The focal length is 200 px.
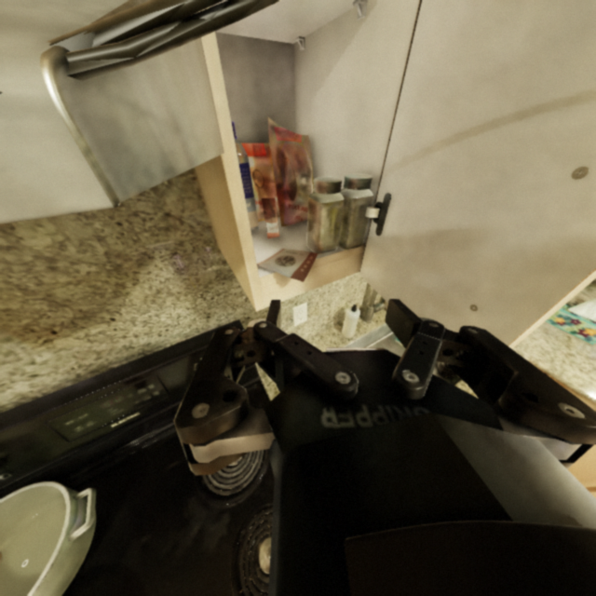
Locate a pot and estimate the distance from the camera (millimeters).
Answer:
[82, 503], 485 millimeters

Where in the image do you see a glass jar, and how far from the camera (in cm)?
(318, 242), 34.4 cm

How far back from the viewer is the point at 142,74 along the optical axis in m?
0.075

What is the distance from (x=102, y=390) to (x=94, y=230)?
0.391m

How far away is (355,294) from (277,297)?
733 millimetres

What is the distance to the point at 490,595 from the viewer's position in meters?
0.020

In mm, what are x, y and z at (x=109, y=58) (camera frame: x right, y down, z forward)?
(-50, -64, 53)

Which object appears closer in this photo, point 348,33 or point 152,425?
point 348,33

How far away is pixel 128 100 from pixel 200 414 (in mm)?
109

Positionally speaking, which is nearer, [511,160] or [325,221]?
[511,160]

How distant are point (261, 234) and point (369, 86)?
0.287m

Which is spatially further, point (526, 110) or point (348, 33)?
point (348, 33)

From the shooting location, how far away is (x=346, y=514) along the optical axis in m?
0.034

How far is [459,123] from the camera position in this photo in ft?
0.639

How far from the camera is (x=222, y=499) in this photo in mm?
541

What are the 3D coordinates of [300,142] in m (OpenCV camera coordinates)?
(0.005, -0.317, 0.402)

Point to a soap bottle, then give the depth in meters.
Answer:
(349, 322), 0.932 meters

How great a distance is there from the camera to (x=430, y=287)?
0.867 feet

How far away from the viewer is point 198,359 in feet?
1.934

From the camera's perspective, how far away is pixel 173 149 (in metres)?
0.095
